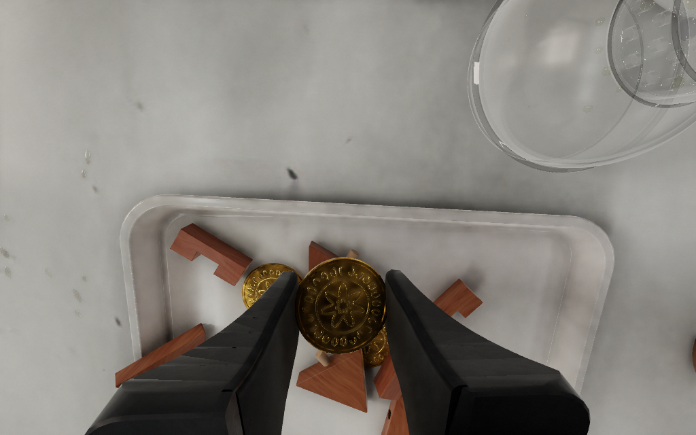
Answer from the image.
Tell me the distance from the viewpoint to the notched wooden stick at (463, 298).
A: 23.9 centimetres
B: 6.5 centimetres
C: 10.1 centimetres
D: 15.5 centimetres
D
What is the distance between the wooden triangle at (341, 372) and the notched wooden stick at (463, 298), measured point to point?
A: 7.5 centimetres
B: 5.0 centimetres
A
closest to cam between the spot at (430, 251) and the spot at (315, 270)?
A: the spot at (430, 251)
B: the spot at (315, 270)
B
how far away is the spot at (303, 365) from the spot at (421, 326)
A: 12.2 centimetres
B: 19.1 centimetres
A
Is it the spot at (364, 178) or the spot at (421, 326) that's closer to the camera?
A: the spot at (421, 326)
B: the spot at (364, 178)
A
Judging from the image, how far is the spot at (24, 150) from the spot at (504, 251)?
A: 11.9 centimetres
B: 24.9 centimetres
B
Taking depth into account, what's the distance between the spot at (430, 251) and the spot at (315, 270)?
A: 7.6 centimetres
B: 15.6 centimetres
A
How far off is the wooden triangle at (341, 372) from whoever took this picture?
A: 8.0 centimetres
B: 3.9 centimetres
C: 34.2 centimetres
D: 16.5 centimetres
D
